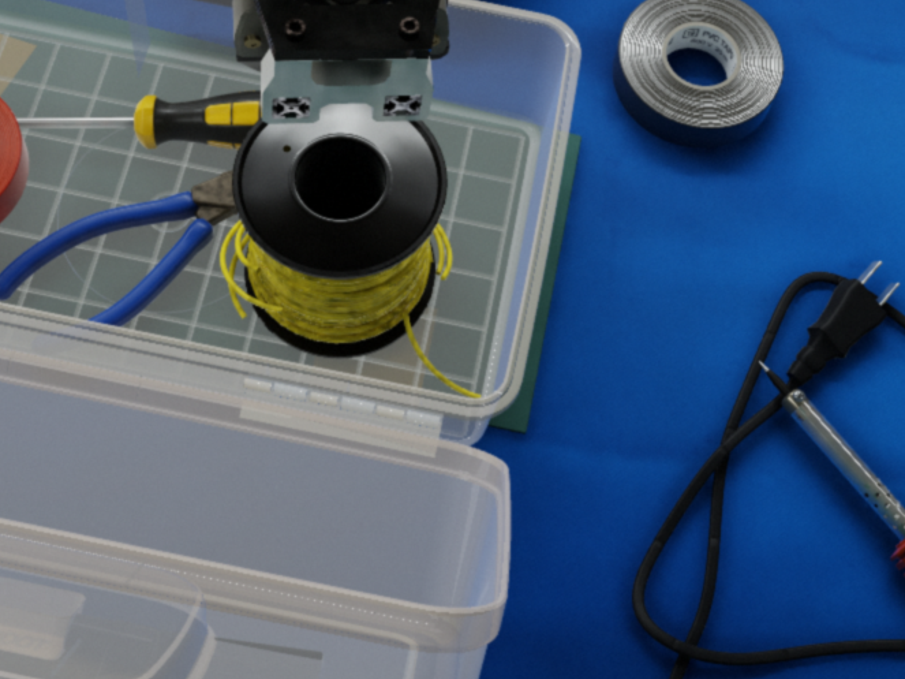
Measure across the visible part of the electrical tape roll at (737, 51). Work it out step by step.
Real size ≈ 7.5 cm
Edge pixels: (622, 30), (771, 104)
Apparent size = √((771 − 622)² + (104 − 30)²) = 166 px
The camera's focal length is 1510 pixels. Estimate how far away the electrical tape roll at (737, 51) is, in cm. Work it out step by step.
Depth = focal length × real size ÷ apparent size = 1510 × 7.5 ÷ 166 = 68.2 cm
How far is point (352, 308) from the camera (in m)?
0.590
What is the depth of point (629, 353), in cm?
63.9
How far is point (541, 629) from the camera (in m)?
0.584
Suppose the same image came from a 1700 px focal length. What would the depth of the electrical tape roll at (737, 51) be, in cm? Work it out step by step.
Depth = focal length × real size ÷ apparent size = 1700 × 7.5 ÷ 166 = 76.8 cm
